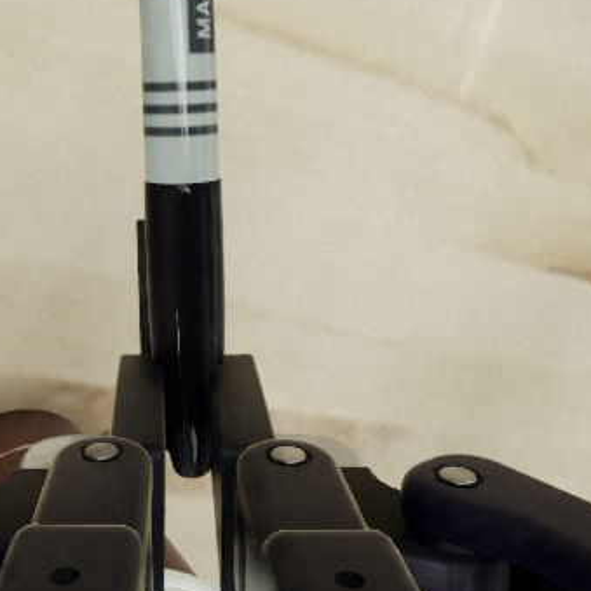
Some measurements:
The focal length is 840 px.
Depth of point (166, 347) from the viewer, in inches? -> 5.4 in.
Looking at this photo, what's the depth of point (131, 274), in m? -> 0.303 m.
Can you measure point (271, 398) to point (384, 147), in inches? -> 4.4 in.
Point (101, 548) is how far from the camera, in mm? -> 76 mm.
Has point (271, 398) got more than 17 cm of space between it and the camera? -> Yep.
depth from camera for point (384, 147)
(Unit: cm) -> 33.7 cm.
